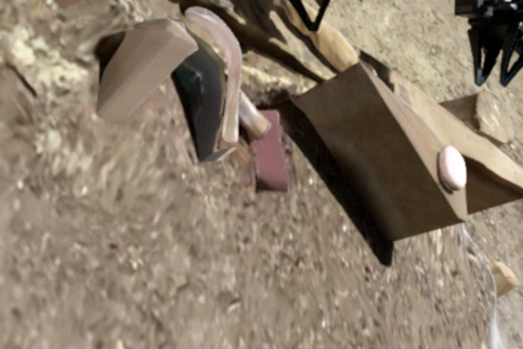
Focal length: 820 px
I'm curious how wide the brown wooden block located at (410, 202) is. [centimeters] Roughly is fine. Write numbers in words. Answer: fourteen centimetres
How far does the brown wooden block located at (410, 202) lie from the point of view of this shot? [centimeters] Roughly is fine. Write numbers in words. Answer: one hundred fifteen centimetres
